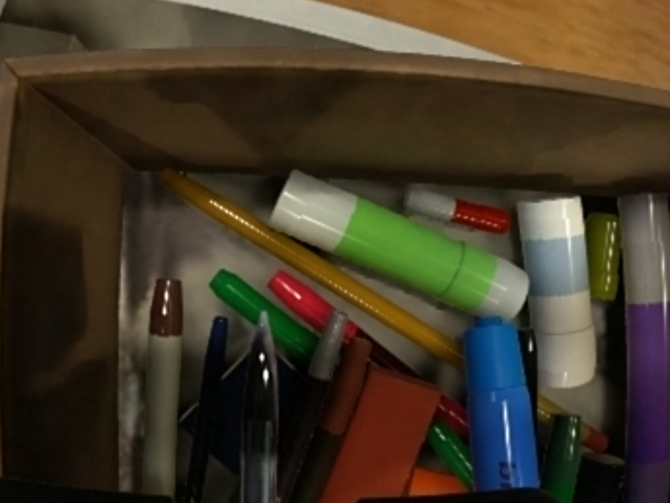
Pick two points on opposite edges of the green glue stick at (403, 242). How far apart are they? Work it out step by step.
Actual size: about 1.7 cm
Opposite edges: (389, 276), (413, 222)
Size in the image = sqrt((413 - 389)^2 + (276 - 222)^2) = 59 px
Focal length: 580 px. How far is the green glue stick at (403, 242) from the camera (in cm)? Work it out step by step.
Depth = focal length * actual size / size in the image = 580 * 1.7 / 59 = 16.7 cm
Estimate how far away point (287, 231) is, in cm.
16.2
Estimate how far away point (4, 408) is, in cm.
9.4
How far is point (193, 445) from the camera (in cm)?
15.8
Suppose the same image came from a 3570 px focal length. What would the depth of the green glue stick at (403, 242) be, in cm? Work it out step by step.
Depth = focal length * actual size / size in the image = 3570 * 1.7 / 59 = 102.9 cm
